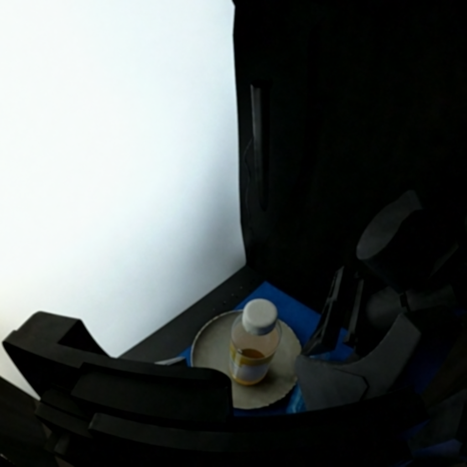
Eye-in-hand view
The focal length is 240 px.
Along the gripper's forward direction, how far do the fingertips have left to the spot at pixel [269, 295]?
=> Estimated 337mm.
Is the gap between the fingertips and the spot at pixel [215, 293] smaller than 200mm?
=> no
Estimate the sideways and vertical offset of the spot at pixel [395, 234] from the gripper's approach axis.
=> Go 103mm to the right and 86mm up.
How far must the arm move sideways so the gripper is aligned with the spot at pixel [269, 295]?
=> Around 71mm to the right.
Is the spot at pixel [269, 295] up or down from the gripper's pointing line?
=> You'd move down.
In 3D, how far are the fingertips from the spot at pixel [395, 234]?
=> Estimated at 136mm.
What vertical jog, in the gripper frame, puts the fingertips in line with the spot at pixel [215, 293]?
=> You'd move 168mm down.
